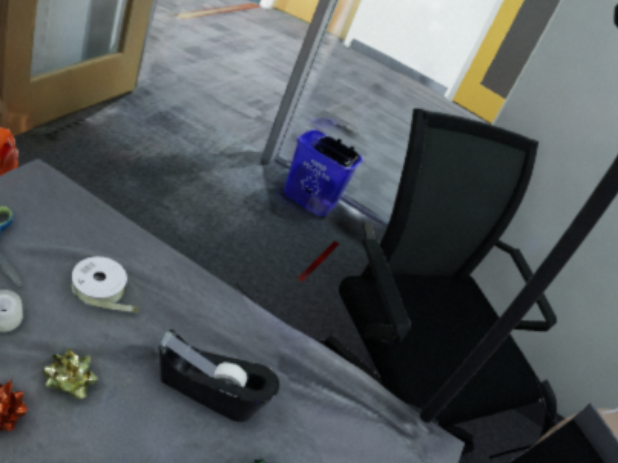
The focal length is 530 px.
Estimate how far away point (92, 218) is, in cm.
85.5
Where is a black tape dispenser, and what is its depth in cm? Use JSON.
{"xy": [195, 367], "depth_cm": 65.7}
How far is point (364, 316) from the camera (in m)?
1.312
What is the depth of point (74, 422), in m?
0.595
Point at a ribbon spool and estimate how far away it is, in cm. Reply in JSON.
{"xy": [97, 284], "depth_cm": 73.2}
